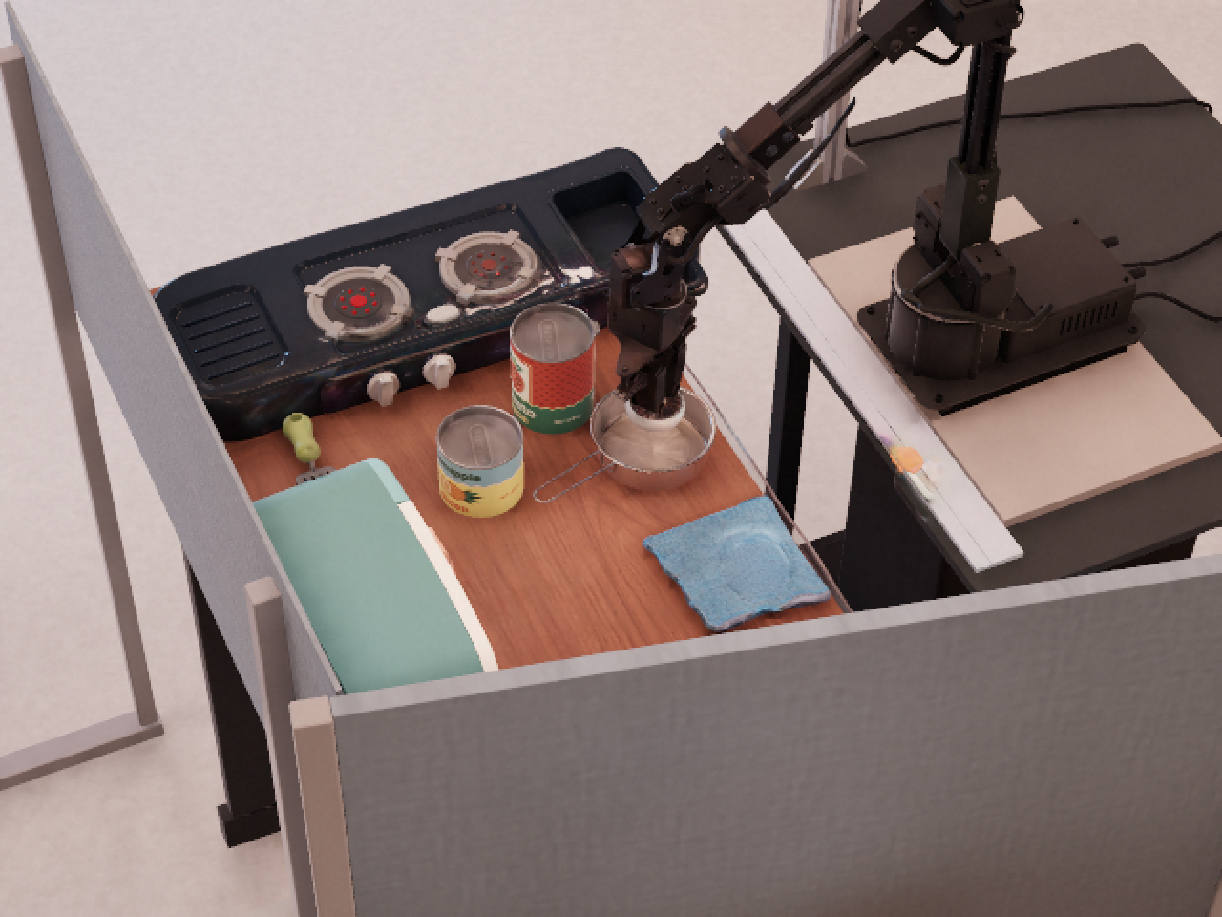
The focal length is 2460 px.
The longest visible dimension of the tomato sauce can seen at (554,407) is 0.10 m.
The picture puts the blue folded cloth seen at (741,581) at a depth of 1.82 m.
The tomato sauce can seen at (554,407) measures 0.06 m across.
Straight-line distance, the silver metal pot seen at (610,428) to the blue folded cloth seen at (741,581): 0.19 m.
